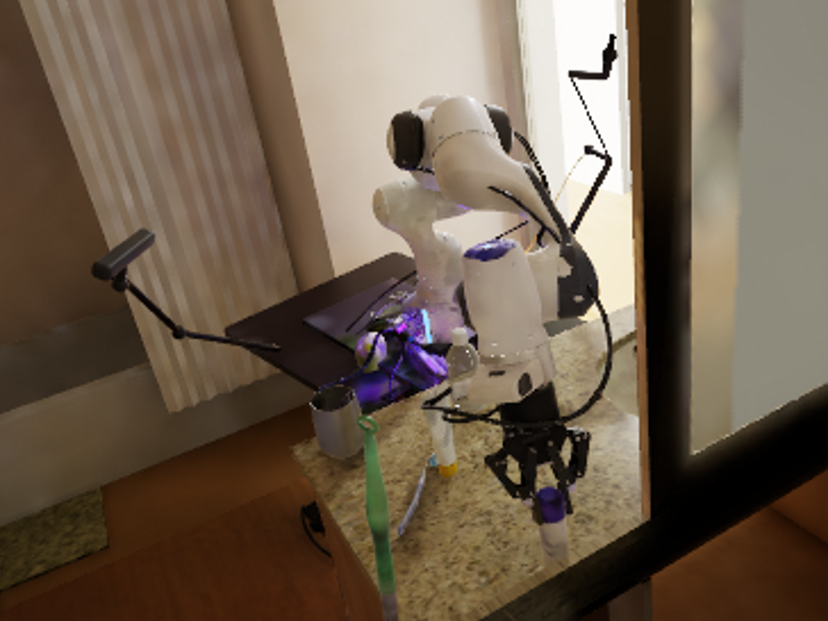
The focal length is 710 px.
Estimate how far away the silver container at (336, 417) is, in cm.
123.3
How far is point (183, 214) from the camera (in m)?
2.53
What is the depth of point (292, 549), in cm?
226.2
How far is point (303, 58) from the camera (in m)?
2.12
